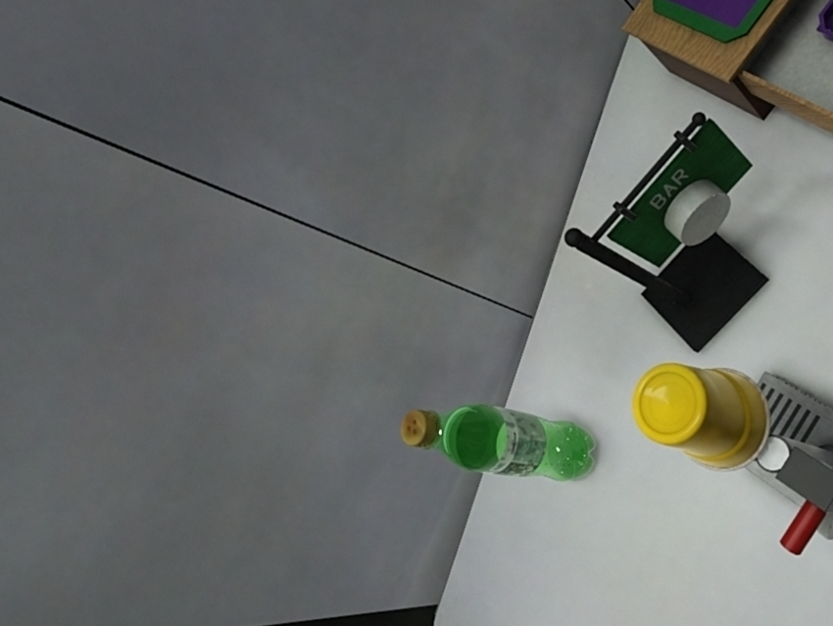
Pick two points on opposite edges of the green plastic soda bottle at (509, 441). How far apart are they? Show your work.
Real size ~ 6.1 cm
Opposite edges: (504, 475), (515, 410)
Size in the image = sqrt((515 - 504)**2 + (475 - 410)**2) = 66 px
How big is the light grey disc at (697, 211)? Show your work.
Real size ~ 5.3 cm
Opposite edges: (674, 235), (720, 189)
Size in the image = sqrt((720 - 674)**2 + (235 - 189)**2) = 65 px
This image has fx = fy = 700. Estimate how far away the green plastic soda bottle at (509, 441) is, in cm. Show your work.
Distance = focal length * real size / size in the image = 700 * 6.1 / 66 = 64.7 cm
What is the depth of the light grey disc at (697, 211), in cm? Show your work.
Distance = focal length * real size / size in the image = 700 * 5.3 / 65 = 57.1 cm
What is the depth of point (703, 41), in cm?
67.7
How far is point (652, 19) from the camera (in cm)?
72.4
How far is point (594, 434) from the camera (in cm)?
75.4
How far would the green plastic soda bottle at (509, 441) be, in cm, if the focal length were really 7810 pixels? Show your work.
Distance = focal length * real size / size in the image = 7810 * 6.1 / 66 = 721.8 cm
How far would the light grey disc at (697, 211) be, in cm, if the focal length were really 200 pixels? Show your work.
Distance = focal length * real size / size in the image = 200 * 5.3 / 65 = 16.3 cm
